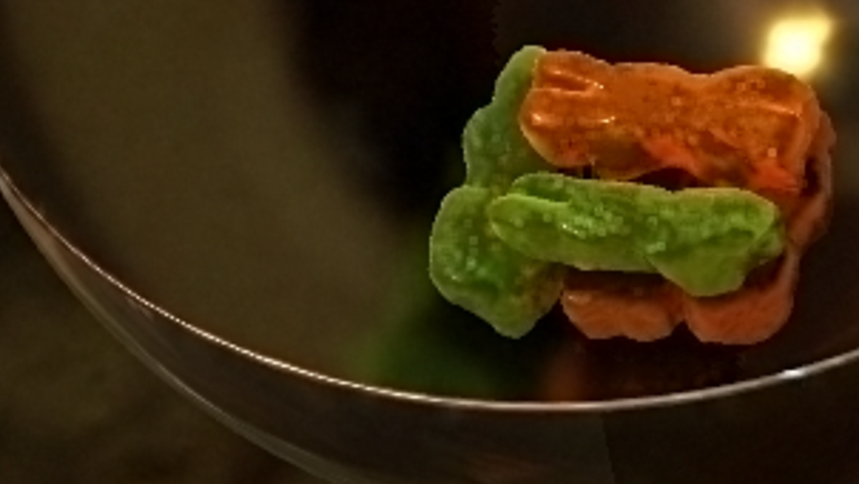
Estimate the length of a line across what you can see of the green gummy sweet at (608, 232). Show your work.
True span ≈ 2.8 cm
Edges: (492, 223), (784, 247)
Span in the image = √((784 − 492)² + (247 − 223)²) = 293 px
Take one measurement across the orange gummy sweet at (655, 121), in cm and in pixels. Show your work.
True span ≈ 2.9 cm
Edges: (521, 111), (813, 133)
Span in the image = √((813 − 521)² + (133 − 111)²) = 293 px
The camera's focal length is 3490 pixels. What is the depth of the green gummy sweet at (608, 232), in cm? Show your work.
Depth = focal length × true span ÷ span in the image = 3490 × 2.8 ÷ 293 = 33.4 cm
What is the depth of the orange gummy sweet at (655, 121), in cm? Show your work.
Depth = focal length × true span ÷ span in the image = 3490 × 2.9 ÷ 293 = 34.5 cm
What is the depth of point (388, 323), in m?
0.34
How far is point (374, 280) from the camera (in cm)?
34.8
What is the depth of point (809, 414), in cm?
27.5
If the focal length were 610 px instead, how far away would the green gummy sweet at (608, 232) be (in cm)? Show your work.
Depth = focal length × true span ÷ span in the image = 610 × 2.8 ÷ 293 = 5.8 cm
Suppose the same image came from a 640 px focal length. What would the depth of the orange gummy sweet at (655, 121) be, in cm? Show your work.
Depth = focal length × true span ÷ span in the image = 640 × 2.9 ÷ 293 = 6.3 cm
